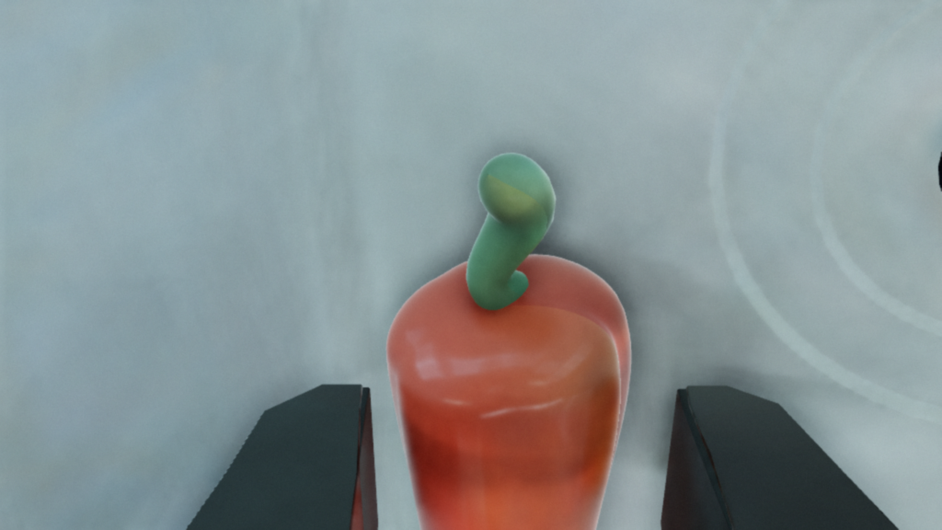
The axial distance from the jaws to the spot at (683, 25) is 0.3 inches.
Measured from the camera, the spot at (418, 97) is 4.4 inches away.
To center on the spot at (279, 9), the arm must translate left.
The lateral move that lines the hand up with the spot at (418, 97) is 0.5 inches left.
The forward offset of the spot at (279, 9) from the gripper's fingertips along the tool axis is 0.8 inches.
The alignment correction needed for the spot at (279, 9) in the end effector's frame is 1.1 inches left and 1.9 inches up.
